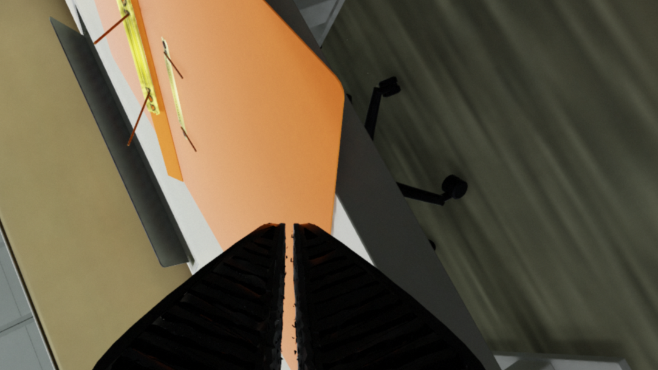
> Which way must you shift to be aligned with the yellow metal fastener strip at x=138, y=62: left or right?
left
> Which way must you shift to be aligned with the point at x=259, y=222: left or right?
left
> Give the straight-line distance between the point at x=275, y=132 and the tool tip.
~11.9 centimeters
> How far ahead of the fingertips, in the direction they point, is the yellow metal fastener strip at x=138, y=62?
~31.9 centimeters
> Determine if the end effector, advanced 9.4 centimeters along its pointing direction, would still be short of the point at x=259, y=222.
yep
